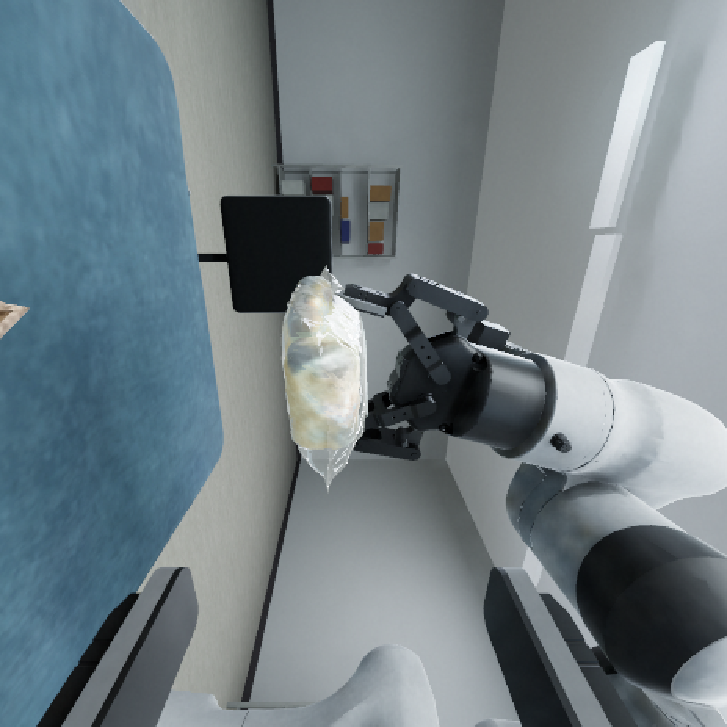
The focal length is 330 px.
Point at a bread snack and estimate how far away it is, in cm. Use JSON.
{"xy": [307, 353], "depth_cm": 17.1}
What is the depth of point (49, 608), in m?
0.317
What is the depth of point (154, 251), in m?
0.490
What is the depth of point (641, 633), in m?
0.192
